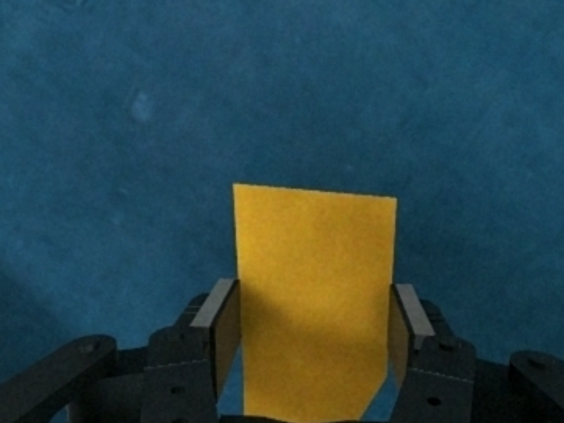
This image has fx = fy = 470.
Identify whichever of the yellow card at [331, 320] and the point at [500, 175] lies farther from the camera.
the point at [500, 175]
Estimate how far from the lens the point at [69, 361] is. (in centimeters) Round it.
10 cm
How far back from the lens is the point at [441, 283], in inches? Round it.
11 in
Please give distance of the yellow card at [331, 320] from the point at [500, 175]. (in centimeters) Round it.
16 cm
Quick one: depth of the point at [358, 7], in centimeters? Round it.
25 cm
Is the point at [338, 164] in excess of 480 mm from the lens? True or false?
false
